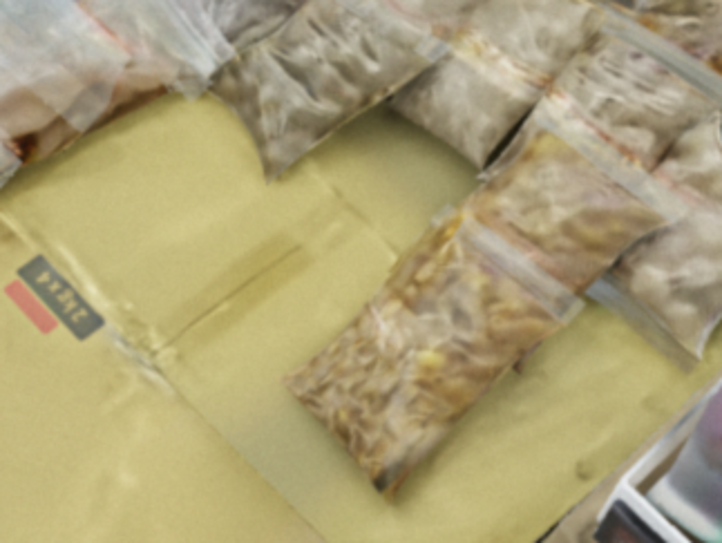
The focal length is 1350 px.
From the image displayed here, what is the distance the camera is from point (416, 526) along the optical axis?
919 mm

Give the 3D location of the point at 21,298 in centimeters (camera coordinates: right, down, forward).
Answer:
(-25.3, 2.0, 101.4)

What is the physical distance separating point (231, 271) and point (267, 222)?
5.4cm

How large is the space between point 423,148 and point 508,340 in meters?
0.23

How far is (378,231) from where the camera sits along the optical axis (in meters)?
1.06

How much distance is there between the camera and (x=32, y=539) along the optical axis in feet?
3.05

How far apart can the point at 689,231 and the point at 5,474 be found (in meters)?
0.53

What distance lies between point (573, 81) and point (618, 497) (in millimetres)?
601

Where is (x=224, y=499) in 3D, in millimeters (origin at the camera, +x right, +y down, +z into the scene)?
(-96, 160, 943)

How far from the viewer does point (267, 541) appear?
92.9 centimetres

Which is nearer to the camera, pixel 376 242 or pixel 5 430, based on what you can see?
pixel 5 430

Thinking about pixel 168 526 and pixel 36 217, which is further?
pixel 36 217

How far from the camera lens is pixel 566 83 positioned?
1.07 m

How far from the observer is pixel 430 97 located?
3.570 feet

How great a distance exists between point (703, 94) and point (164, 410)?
0.49 meters

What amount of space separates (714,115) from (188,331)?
0.45 metres

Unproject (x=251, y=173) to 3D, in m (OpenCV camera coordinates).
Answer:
(-0.087, -0.078, 1.078)

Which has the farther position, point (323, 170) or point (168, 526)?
point (323, 170)

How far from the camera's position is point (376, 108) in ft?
3.70

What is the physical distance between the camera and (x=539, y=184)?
1.00m

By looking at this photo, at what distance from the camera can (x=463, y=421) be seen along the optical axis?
96.7 centimetres
